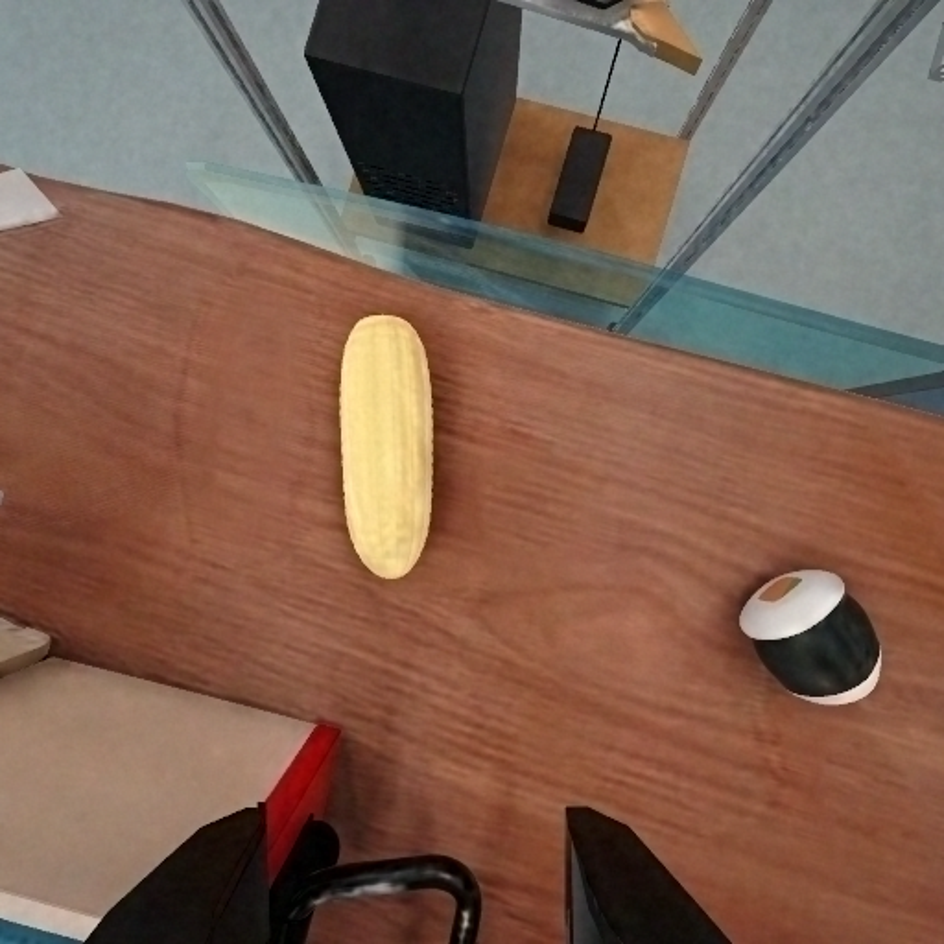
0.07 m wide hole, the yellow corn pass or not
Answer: Yes.
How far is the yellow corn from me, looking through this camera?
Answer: About 0.155 m.
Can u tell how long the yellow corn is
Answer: About 0.090 m.
